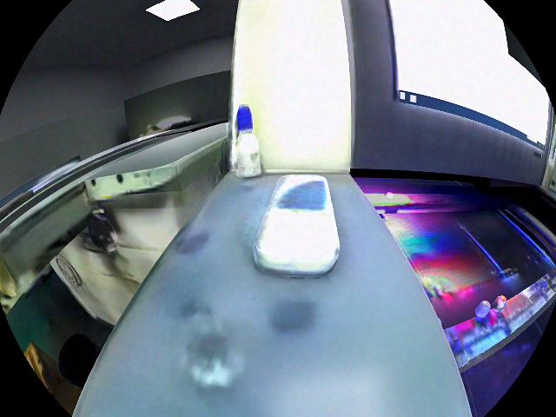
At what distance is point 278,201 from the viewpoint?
14.1 cm

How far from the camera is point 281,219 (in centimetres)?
12.0

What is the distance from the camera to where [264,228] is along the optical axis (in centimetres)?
11.2

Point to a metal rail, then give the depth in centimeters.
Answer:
(461, 338), 8.9 centimeters

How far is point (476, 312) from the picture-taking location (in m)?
0.101

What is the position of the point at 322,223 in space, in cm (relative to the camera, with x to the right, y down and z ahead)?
(2.6, 0.9, 11.3)

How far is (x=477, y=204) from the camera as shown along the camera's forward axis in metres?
0.282

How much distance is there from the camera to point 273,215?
0.124m

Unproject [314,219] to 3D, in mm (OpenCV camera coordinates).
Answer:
(22, 6, 118)

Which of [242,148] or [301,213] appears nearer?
[301,213]

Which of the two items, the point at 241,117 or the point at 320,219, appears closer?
the point at 320,219

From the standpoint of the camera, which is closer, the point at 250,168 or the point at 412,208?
the point at 250,168

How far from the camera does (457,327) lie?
0.099m

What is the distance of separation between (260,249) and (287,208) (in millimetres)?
42

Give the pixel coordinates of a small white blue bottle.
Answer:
(245, 151)

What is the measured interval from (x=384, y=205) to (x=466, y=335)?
24.3 centimetres

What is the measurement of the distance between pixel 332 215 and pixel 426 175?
651 millimetres

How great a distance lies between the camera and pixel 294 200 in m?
0.142
